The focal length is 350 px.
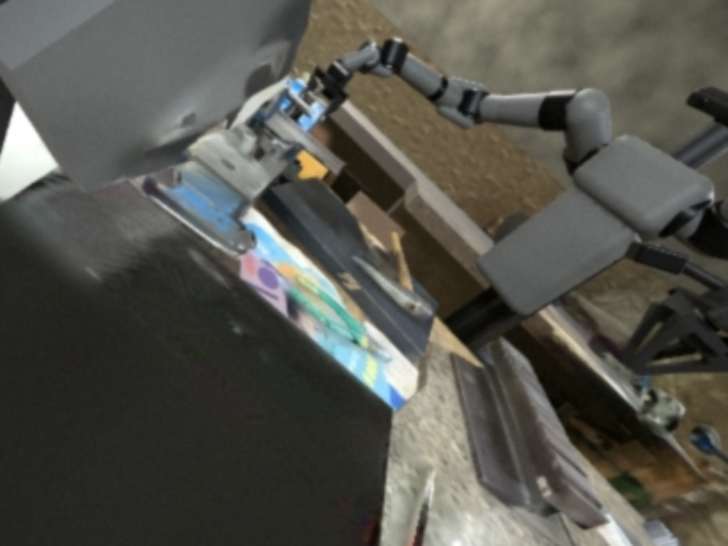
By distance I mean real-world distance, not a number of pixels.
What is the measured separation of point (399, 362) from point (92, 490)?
1.135 feet

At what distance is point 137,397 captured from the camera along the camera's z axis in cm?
17.3

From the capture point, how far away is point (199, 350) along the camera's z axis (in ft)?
0.728

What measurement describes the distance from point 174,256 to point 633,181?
2.870 ft

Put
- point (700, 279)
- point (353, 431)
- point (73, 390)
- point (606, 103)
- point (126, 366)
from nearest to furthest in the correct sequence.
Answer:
point (73, 390), point (126, 366), point (353, 431), point (700, 279), point (606, 103)

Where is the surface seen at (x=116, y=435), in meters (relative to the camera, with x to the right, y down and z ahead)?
(-0.122, 0.080, 0.156)

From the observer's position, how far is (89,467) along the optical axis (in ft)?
0.462

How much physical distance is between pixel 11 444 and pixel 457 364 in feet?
1.587

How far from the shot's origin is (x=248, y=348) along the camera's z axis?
0.256 m

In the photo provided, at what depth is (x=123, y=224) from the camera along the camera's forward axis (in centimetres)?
24.1

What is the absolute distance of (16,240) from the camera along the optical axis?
17.4 cm

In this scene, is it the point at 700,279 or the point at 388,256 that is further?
the point at 388,256

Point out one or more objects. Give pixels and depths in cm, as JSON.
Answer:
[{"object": "grooved steel anvil block", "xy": [525, 431], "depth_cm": 42.0}, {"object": "hammer", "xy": [399, 296], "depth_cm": 49.9}, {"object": "dark rectangular board", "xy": [319, 204], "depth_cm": 55.0}, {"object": "green handled pliers", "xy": [355, 327], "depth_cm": 40.6}]

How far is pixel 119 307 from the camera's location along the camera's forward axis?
0.197 m

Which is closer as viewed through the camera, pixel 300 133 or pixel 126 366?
pixel 126 366

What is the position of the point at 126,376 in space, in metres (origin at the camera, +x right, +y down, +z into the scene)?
(-0.132, 0.058, 0.176)

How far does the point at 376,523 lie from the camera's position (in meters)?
0.243

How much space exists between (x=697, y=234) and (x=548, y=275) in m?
0.239
